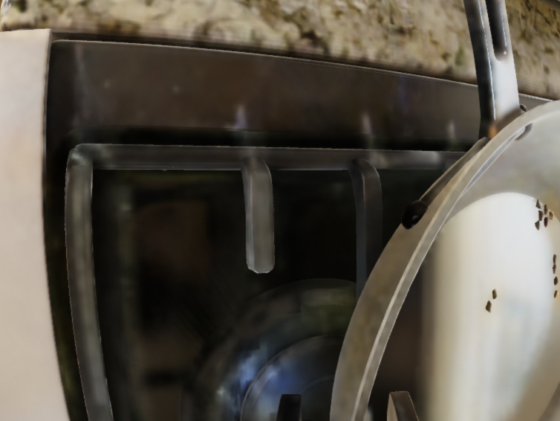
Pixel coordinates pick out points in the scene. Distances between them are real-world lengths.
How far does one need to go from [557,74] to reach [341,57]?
7.80 inches

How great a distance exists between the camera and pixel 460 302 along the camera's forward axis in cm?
20.2

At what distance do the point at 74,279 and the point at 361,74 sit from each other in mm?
152

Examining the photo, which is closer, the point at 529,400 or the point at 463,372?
the point at 463,372

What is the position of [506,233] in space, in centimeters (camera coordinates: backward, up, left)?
(-21.3, -1.5, -12.2)

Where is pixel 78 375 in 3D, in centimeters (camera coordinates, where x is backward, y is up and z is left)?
(-15.8, -6.9, 8.3)

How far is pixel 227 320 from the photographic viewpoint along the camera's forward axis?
20.7 cm

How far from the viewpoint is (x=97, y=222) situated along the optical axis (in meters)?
0.178

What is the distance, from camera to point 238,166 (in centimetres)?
17.1

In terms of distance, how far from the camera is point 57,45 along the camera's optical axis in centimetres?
14.4

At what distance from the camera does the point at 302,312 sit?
215 mm

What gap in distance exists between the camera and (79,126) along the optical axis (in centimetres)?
15.1

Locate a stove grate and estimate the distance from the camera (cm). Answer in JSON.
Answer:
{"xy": [93, 391], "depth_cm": 14.2}

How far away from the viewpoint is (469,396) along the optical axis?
0.690ft

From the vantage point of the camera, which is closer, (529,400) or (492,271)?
(492,271)

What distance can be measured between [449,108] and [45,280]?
0.687 feet

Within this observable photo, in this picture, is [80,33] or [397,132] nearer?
[80,33]

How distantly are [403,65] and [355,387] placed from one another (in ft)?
0.550
